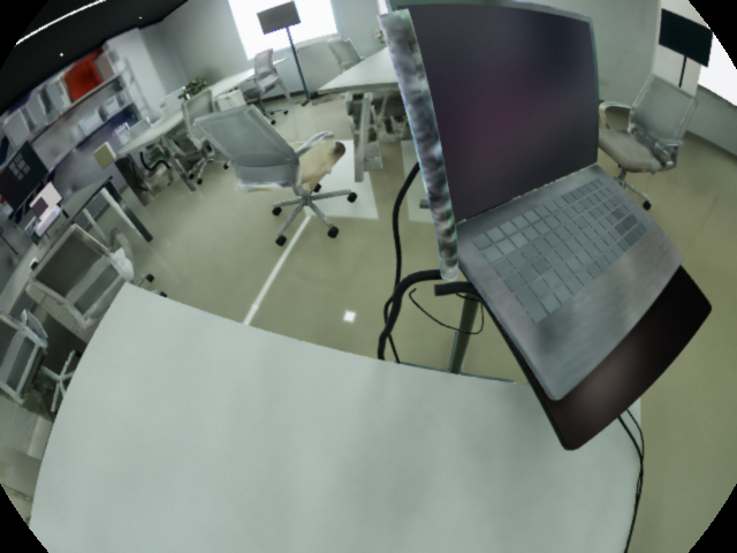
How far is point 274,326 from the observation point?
4.447ft

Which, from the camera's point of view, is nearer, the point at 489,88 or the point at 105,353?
the point at 489,88

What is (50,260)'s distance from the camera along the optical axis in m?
0.812

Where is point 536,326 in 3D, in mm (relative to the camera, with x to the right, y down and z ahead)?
(147, 44, 224)

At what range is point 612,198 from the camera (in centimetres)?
28.9

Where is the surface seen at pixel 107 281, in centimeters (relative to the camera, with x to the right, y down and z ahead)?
(-148.1, 2.9, 118.5)

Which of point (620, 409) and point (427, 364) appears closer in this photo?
point (620, 409)

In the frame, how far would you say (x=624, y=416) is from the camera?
0.262m

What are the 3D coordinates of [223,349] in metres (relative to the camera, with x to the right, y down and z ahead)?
(-0.251, 0.127, 0.452)

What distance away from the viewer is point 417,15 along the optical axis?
0.538 feet

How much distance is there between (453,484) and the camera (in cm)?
27.7

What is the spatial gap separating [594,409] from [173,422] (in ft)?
1.899

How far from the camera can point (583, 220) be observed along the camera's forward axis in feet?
0.903

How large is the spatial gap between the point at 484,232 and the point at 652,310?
8.97 inches

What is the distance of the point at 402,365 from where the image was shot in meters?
0.388

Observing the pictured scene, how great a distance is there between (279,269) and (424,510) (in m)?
1.483

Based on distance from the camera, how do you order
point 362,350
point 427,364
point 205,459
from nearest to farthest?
1. point 205,459
2. point 427,364
3. point 362,350

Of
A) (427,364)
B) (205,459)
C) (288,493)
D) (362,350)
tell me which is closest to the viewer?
(288,493)

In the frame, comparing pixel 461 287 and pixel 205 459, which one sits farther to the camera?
pixel 205 459

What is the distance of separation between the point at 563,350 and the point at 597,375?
1.90 inches

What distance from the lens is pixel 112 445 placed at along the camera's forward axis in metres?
0.345

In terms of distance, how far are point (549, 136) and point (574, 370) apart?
261 millimetres

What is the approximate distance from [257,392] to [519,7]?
1.940ft
